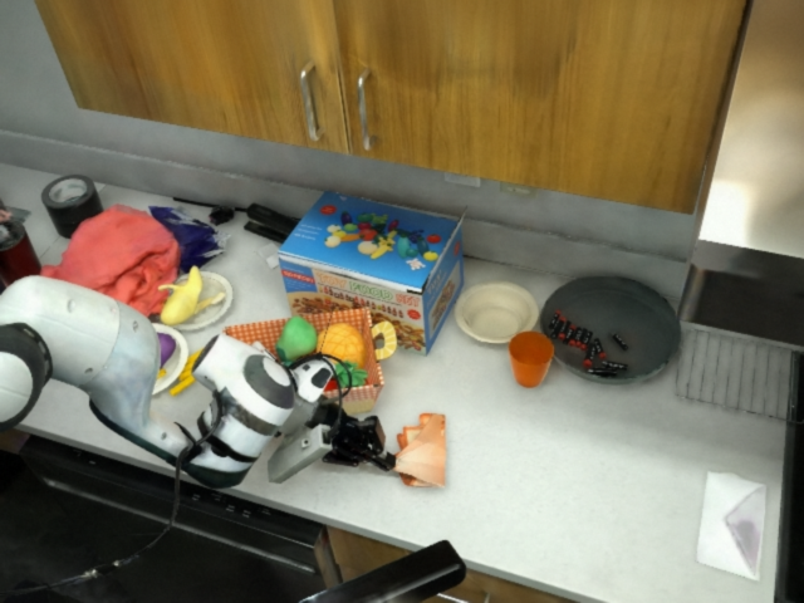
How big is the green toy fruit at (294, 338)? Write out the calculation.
Actual size ≈ 7.9 cm
Opposite edges: (275, 348), (315, 328)
Size in the image = √((315 - 275)² + (348 - 328)²) = 45 px
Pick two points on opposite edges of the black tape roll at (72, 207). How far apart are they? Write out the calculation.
Actual size ≈ 11.1 cm
Opposite edges: (46, 209), (96, 188)
Size in the image = √((96 - 46)² + (209 - 188)²) = 54 px
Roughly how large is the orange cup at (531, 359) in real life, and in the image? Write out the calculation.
Actual size ≈ 10.1 cm
Opposite edges: (531, 330), (531, 388)
Size in the image = 388 - 330 = 58 px
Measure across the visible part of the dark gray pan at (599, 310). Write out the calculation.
Actual size ≈ 25.1 cm
Opposite edges: (540, 330), (680, 330)
Size in the image = 680 - 540 = 140 px
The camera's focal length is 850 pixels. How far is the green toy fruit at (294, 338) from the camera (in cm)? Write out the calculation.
Depth = focal length · actual size / size in the image = 850 · 7.9 / 45 = 149.2 cm
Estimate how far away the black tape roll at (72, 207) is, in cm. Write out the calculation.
Depth = focal length · actual size / size in the image = 850 · 11.1 / 54 = 174.7 cm
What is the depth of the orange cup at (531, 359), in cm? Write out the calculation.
Depth = focal length · actual size / size in the image = 850 · 10.1 / 58 = 148.0 cm
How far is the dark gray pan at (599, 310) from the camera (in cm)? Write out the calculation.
Depth = focal length · actual size / size in the image = 850 · 25.1 / 140 = 152.4 cm
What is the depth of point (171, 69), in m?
1.167
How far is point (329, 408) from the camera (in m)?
1.271
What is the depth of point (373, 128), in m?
1.121
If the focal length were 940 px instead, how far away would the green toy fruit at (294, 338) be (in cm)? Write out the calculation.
Depth = focal length · actual size / size in the image = 940 · 7.9 / 45 = 165.0 cm
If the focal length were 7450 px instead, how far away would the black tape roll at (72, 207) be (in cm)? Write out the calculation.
Depth = focal length · actual size / size in the image = 7450 · 11.1 / 54 = 1531.4 cm
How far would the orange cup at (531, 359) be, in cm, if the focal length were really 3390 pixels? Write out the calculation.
Depth = focal length · actual size / size in the image = 3390 · 10.1 / 58 = 590.3 cm
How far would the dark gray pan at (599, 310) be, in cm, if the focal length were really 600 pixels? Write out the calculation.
Depth = focal length · actual size / size in the image = 600 · 25.1 / 140 = 107.6 cm
